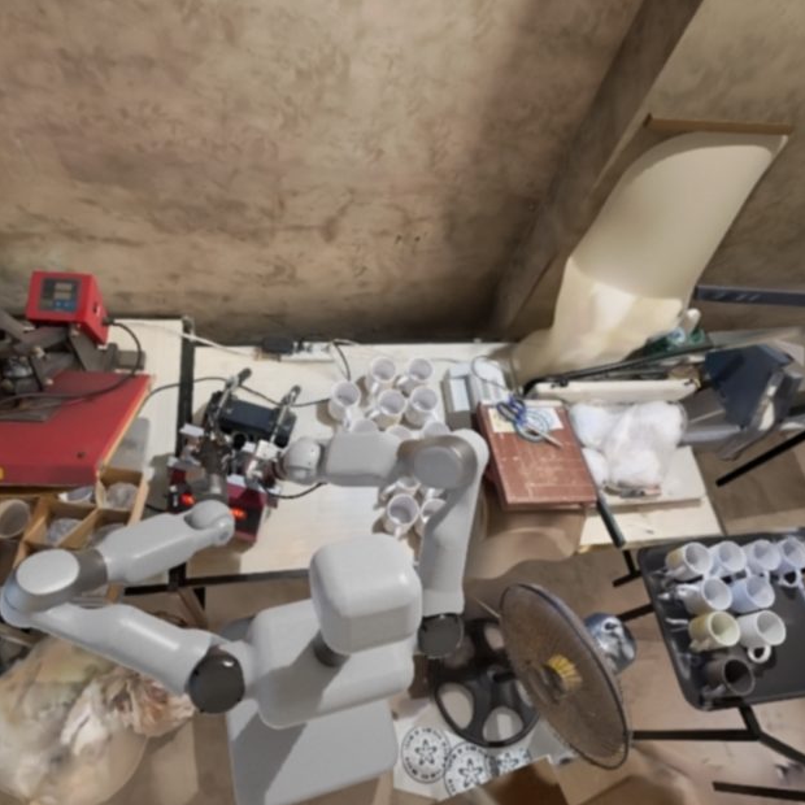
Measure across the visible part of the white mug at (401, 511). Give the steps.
Actual size ~ 11.6 cm
Endpoints: (388, 532), (411, 497)
Size in pixels = sqrt((411 - 388)**2 + (532 - 497)**2) = 42 px
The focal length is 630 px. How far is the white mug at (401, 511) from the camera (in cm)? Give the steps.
Distance = focal length * actual size / size in pixels = 630 * 11.6 / 42 = 174.0 cm
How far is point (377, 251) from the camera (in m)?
1.862
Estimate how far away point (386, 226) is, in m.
1.775
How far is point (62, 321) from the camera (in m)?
1.474
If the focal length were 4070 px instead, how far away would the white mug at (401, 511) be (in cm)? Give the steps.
Distance = focal length * actual size / size in pixels = 4070 * 11.6 / 42 = 1124.1 cm
